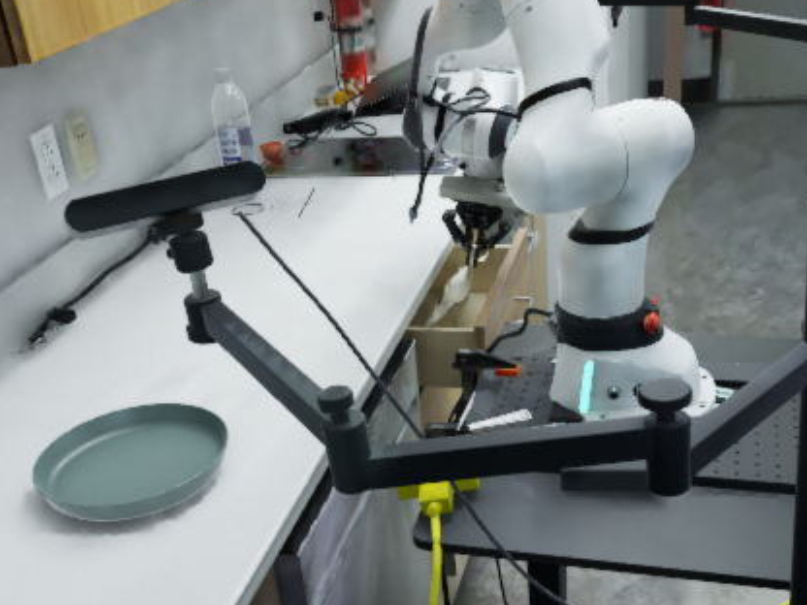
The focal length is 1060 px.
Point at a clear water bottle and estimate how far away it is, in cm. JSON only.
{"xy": [227, 103], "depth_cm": 210.6}
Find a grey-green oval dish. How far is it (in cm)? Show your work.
Pixel: (154, 448)
Edges: (35, 486), (228, 438)
Apparent size = sqrt((228 - 35)**2 + (486 - 438)**2) = 199 px
Physical size ~ 25.0 cm
Distance = focal length * physical size / apparent size = 1060 * 25.0 / 199 = 133.2 cm
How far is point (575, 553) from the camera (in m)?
1.26
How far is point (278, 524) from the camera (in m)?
1.25
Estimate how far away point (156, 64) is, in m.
2.17
